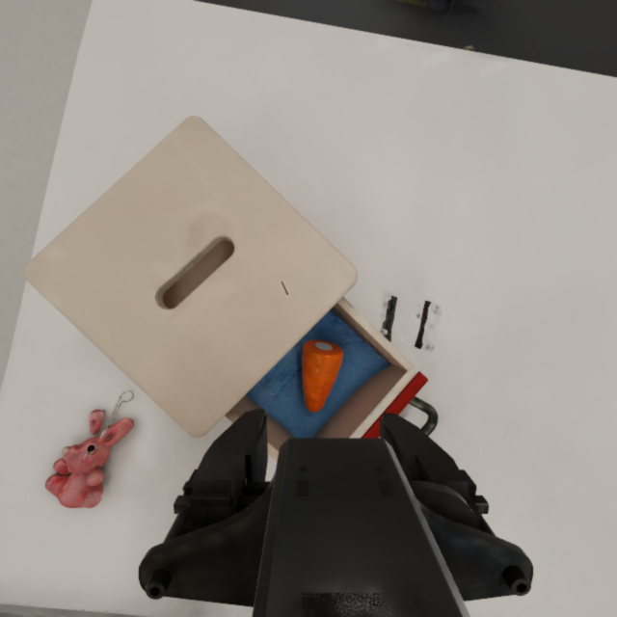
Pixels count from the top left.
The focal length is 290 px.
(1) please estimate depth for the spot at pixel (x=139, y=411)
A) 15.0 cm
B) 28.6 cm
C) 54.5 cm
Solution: B
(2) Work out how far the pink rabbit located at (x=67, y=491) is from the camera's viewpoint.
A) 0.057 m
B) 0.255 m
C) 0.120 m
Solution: B
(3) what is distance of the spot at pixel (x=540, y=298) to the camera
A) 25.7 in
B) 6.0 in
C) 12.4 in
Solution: C
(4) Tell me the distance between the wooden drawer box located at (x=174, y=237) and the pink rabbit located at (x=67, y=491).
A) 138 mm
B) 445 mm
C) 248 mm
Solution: C
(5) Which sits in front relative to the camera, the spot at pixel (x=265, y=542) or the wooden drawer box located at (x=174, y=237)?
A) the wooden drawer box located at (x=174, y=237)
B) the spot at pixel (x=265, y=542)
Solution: B
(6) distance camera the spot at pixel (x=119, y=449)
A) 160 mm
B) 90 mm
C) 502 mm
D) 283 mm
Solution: D
